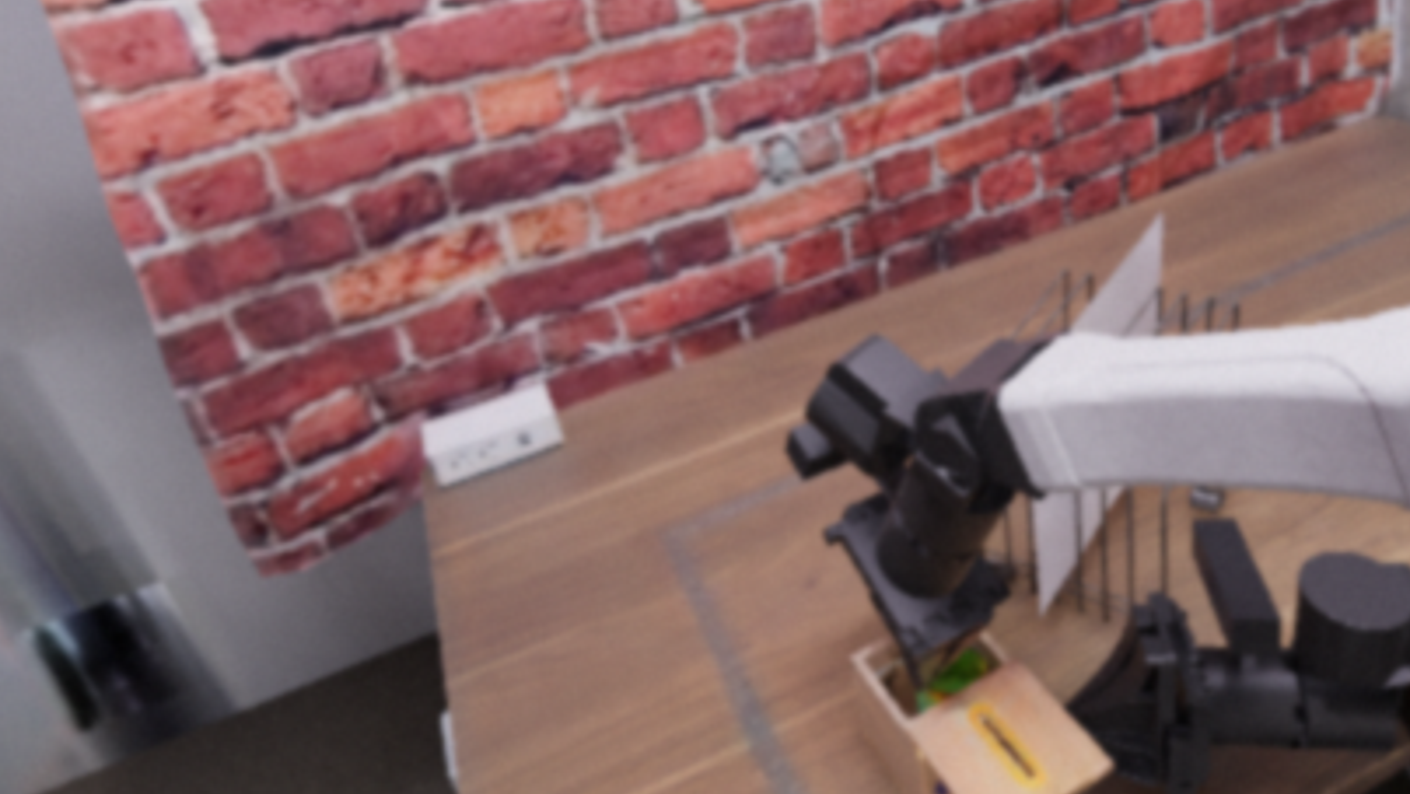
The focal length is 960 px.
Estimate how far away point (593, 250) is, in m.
1.09
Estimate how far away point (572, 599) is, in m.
0.87
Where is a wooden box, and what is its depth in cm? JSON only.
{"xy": [960, 767], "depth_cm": 57.6}
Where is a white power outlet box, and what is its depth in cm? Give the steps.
Position in the image: (516, 417)
Endpoints: (427, 458), (555, 413)
Span in pixels = sqrt((555 - 427)**2 + (458 - 413)**2) = 136 px
Physical span ~ 13.8 cm
Distance from the camera = focal length * physical span / span in pixels = 960 * 13.8 / 136 = 97.4 cm
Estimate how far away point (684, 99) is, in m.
1.06
